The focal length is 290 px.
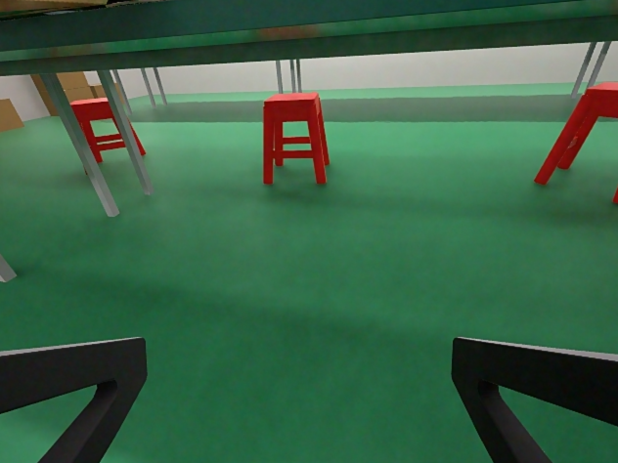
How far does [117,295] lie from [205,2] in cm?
107.1

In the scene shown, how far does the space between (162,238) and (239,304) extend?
0.609 m

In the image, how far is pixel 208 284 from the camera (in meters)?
1.050

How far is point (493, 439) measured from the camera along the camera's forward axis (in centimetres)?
7.4

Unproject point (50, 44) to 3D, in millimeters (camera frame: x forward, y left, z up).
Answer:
(291, 258, 186)

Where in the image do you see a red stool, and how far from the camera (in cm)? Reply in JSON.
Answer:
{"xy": [279, 105], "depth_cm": 157.9}

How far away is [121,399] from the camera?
0.270 ft

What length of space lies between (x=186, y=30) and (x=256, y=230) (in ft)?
3.676

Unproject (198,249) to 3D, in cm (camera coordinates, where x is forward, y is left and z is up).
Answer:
(124.2, 46.8, -7.7)

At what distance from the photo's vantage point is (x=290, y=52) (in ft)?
1.946

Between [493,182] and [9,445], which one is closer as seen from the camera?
[9,445]

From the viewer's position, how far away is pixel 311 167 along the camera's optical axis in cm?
200.6

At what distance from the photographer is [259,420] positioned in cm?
65.5

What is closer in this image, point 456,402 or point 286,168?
point 456,402

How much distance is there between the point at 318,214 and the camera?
1442mm

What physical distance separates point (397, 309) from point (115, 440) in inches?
30.47

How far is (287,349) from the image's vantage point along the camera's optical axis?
2.646 feet

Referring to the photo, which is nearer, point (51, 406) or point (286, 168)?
point (51, 406)
